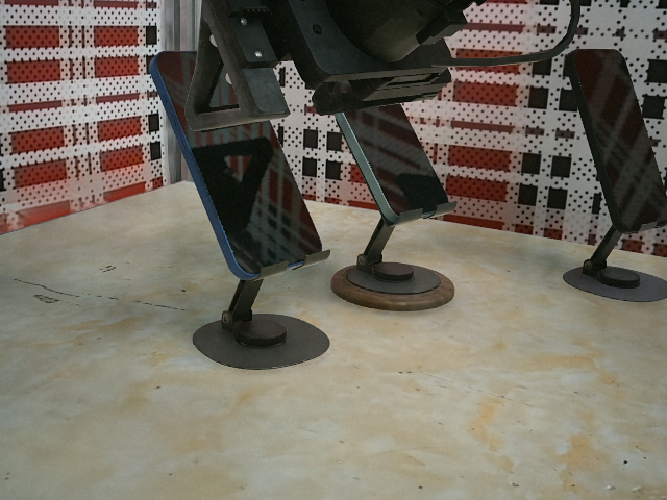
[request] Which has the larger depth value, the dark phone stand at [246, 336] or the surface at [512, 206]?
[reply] surface at [512, 206]
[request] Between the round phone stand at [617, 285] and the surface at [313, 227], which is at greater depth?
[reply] round phone stand at [617, 285]
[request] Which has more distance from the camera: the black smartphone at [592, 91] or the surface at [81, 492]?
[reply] black smartphone at [592, 91]
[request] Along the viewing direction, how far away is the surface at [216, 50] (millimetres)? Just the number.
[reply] 411
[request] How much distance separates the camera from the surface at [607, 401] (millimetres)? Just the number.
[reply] 461
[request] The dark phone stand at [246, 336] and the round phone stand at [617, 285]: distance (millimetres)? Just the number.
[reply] 317
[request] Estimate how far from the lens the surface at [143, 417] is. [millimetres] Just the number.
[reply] 419
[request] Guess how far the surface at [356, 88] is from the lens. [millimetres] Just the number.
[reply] 417
